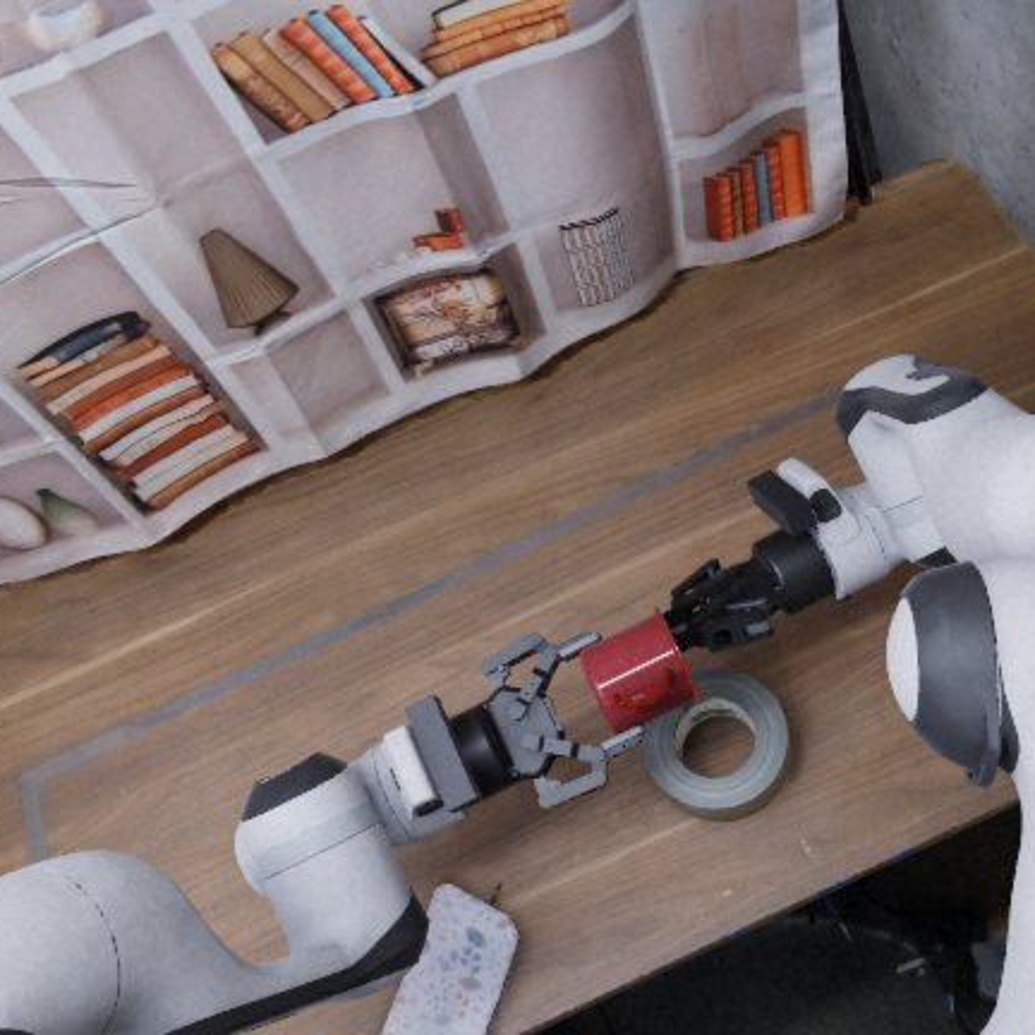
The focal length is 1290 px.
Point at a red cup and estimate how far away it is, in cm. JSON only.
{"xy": [619, 672], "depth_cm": 106.1}
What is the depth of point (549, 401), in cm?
150.4
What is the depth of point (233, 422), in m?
1.38
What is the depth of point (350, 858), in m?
0.95
